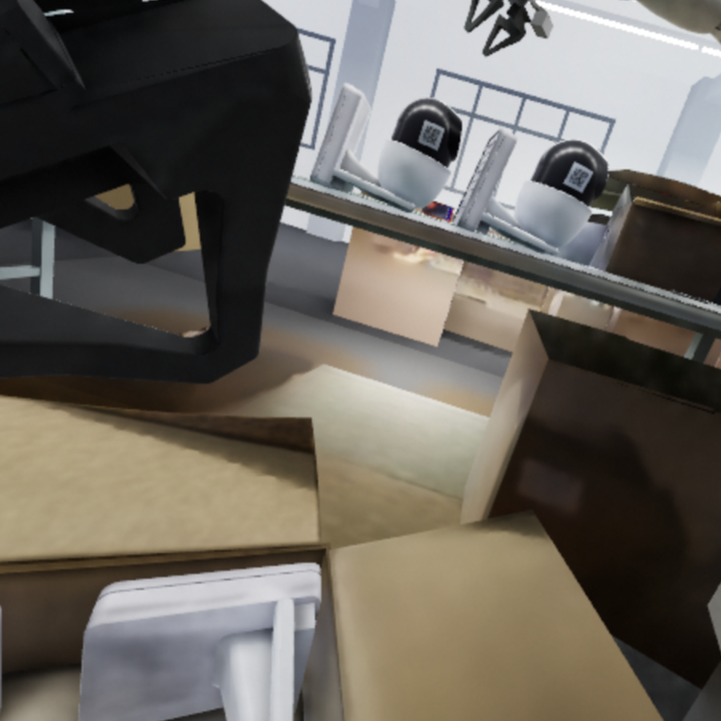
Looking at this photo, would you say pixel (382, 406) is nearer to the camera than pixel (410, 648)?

No

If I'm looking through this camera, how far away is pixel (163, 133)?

41 millimeters or so.

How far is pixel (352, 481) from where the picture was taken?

Looks like 1169 millimeters.

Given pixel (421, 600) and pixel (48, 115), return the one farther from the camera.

It would be pixel (421, 600).

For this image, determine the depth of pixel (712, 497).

557 millimeters, roughly.

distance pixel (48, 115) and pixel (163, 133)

My estimate is 8 millimeters.

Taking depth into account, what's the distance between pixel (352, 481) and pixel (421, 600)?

About 840 millimeters.

